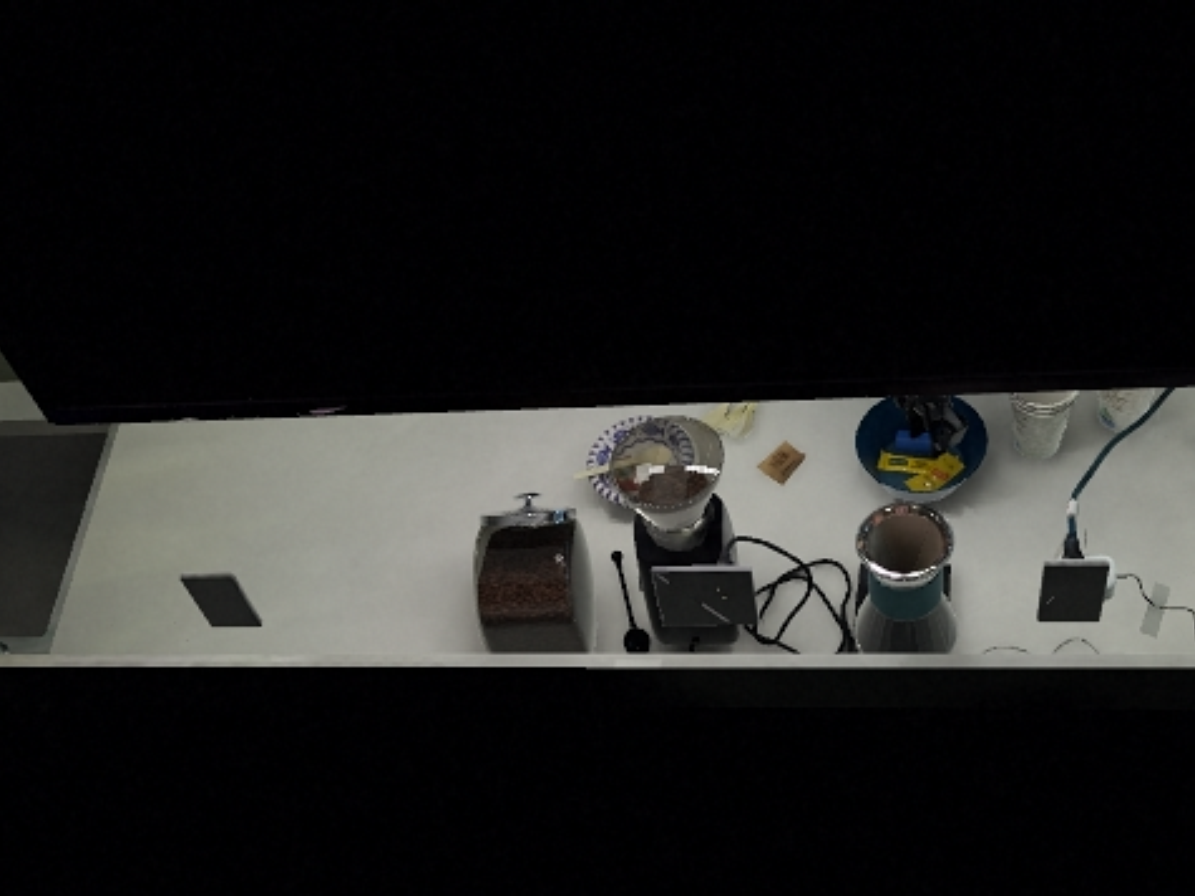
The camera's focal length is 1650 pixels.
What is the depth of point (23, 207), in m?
1.504
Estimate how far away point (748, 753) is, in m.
2.260
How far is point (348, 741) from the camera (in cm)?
235.7
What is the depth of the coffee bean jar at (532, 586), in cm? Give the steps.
True size ≈ 16.2 cm
Edge pixels: (473, 586), (593, 586)
Size in pixels = 593 − 473 = 120 px
Distance = focal length × true size / size in pixels = 1650 × 16.2 / 120 = 222.8 cm
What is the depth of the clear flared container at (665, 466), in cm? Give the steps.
True size ≈ 13.8 cm
Edge pixels: (611, 479), (721, 443)
Size in pixels = √((721 − 611)² + (479 − 443)²) = 116 px
Distance = focal length × true size / size in pixels = 1650 × 13.8 / 116 = 196.3 cm
